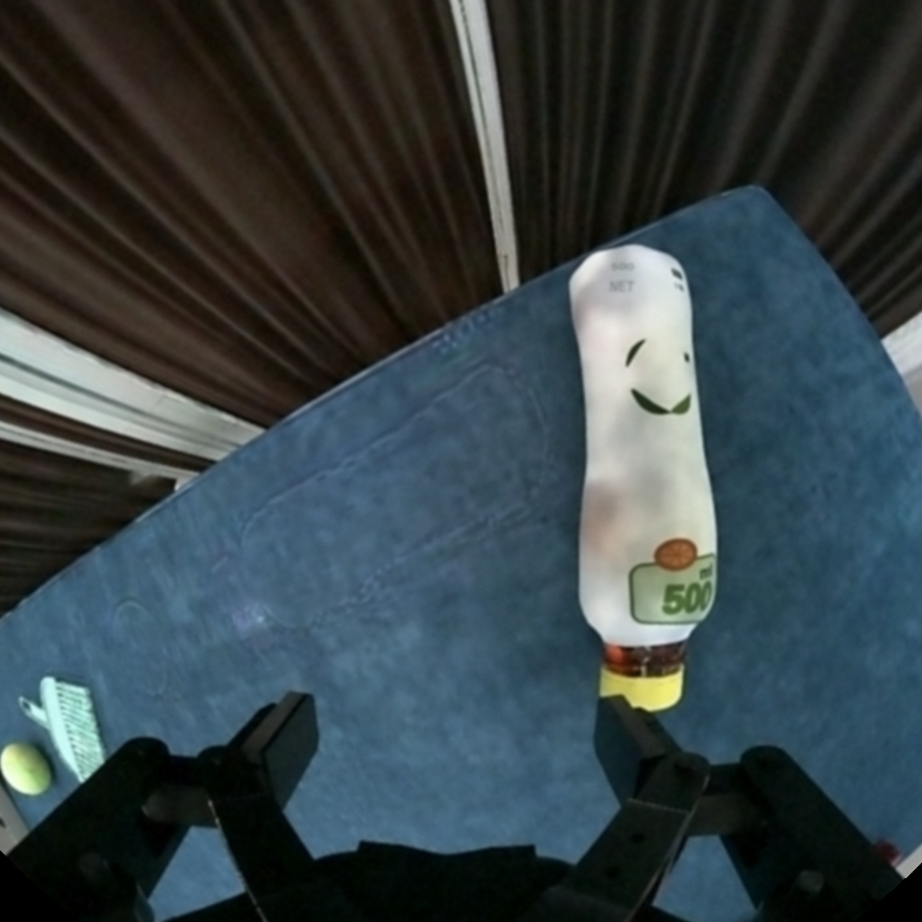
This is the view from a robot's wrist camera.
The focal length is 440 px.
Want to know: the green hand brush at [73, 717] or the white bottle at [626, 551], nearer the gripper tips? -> the white bottle
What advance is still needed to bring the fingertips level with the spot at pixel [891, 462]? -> approximately 7.1 centimetres
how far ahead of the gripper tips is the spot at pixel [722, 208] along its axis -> approximately 10.6 centimetres
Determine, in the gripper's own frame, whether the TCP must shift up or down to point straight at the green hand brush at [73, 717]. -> down
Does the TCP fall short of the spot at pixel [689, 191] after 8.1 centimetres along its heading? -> yes
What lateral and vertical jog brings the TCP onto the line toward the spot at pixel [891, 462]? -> right 28.1 centimetres, then up 7.2 centimetres
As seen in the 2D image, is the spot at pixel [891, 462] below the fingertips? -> no
